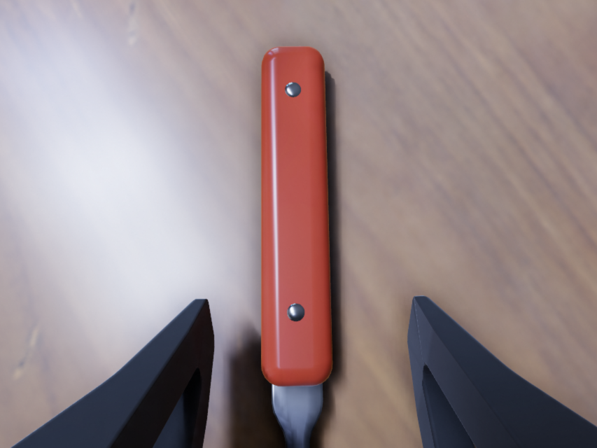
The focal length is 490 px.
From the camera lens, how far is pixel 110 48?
0.141 meters

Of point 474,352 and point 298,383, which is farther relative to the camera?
point 298,383

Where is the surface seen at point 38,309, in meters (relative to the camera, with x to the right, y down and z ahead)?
(-0.067, 0.022, 0.127)

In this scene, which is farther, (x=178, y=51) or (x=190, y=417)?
(x=178, y=51)

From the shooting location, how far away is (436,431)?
0.093 m

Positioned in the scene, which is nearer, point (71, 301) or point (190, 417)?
point (190, 417)

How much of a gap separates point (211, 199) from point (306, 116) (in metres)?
0.034

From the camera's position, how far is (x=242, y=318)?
4.94 inches

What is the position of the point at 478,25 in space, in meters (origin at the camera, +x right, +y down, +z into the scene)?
(0.052, -0.058, 0.141)

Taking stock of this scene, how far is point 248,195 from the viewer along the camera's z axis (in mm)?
132

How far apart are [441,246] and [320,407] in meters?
0.052

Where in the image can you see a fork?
(282, 264)

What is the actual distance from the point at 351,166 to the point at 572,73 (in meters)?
0.069

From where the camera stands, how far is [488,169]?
0.132m

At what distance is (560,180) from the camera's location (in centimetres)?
13.2

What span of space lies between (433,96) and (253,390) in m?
0.093

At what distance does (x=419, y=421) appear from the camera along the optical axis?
10.2 centimetres

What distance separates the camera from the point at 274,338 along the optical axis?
0.373 ft
